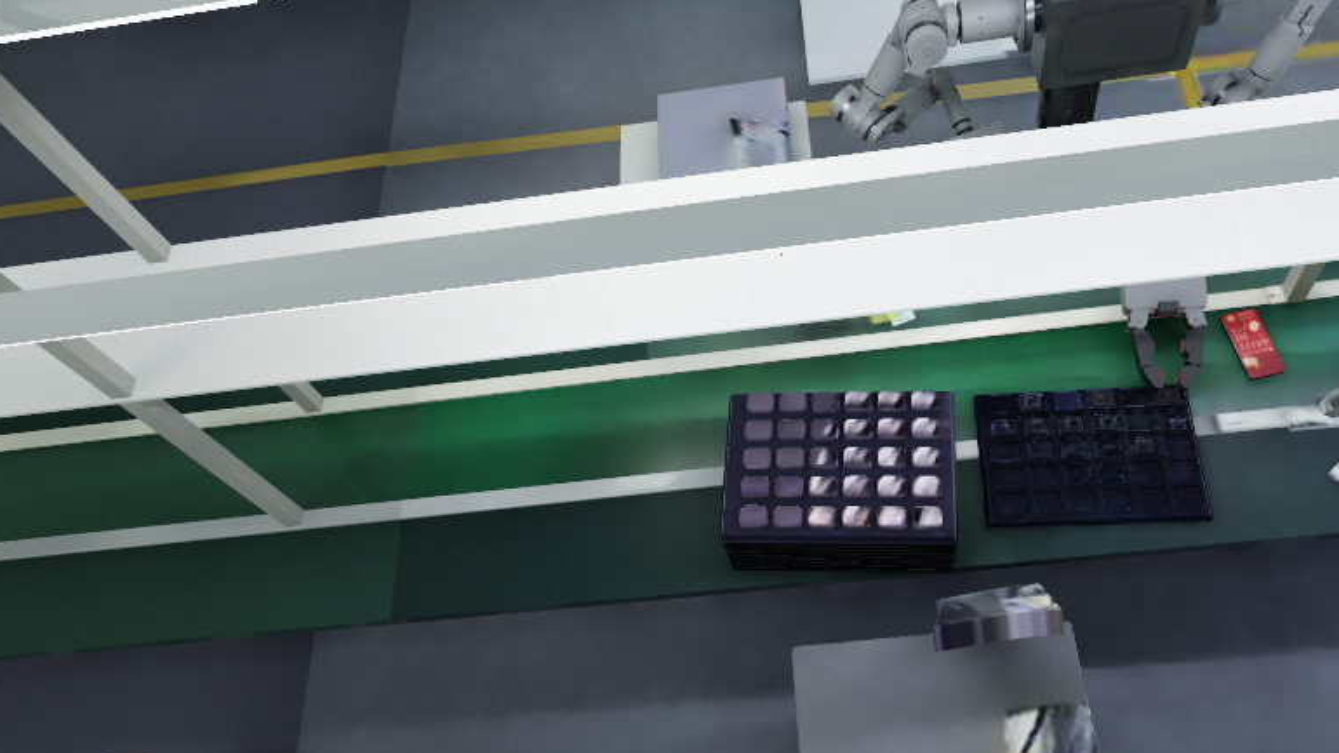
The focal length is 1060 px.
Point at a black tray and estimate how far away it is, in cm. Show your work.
Location: (1005, 473)
Edges: (979, 464), (1199, 452)
Size in pixels = √((1199 - 979)² + (464 - 452)²) = 220 px
Physical size ≈ 47.0 cm
Depth = focal length × physical size / size in pixels = 1060 × 47.0 / 220 = 226.5 cm
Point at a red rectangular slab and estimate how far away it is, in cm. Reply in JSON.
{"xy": [1259, 359], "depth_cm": 240.2}
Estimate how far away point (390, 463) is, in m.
2.619
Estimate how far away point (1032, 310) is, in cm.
255.5
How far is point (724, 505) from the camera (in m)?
2.218
